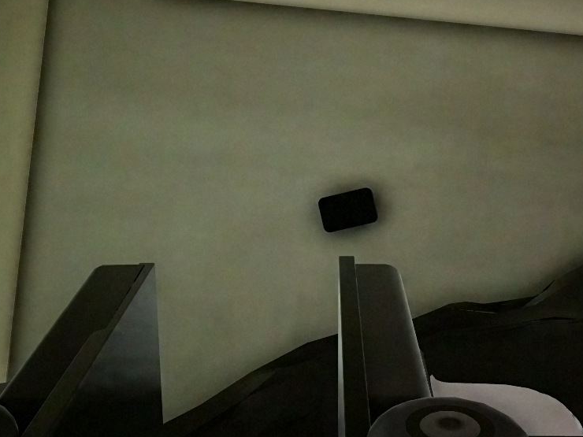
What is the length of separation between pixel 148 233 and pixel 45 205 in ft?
0.083

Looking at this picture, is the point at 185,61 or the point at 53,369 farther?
the point at 185,61

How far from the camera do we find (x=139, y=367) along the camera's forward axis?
9.8cm

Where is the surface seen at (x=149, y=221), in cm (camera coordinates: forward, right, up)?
(20.0, -3.2, -0.1)

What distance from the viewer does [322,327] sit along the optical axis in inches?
7.62

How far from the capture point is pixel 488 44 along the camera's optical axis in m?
0.185

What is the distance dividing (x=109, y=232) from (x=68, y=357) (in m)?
0.125

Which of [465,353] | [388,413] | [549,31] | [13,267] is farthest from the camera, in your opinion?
[13,267]

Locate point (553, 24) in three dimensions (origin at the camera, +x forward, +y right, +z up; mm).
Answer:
(174, 52, 38)

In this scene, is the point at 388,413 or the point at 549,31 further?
the point at 549,31

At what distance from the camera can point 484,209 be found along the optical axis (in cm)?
18.6

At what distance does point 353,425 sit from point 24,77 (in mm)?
153

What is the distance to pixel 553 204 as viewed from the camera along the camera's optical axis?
0.183 metres

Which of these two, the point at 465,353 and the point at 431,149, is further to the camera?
the point at 431,149

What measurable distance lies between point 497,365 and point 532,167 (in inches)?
2.05

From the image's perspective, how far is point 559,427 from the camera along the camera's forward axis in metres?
0.071

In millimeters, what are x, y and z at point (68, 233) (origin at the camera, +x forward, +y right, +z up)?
(204, -50, -3)

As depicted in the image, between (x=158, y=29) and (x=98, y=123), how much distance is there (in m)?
0.025

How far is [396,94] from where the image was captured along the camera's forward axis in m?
0.189

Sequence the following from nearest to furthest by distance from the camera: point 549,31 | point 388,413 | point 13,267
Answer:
point 388,413 → point 549,31 → point 13,267

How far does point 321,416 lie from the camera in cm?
15.5

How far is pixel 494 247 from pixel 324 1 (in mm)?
62

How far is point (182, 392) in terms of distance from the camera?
20.0cm
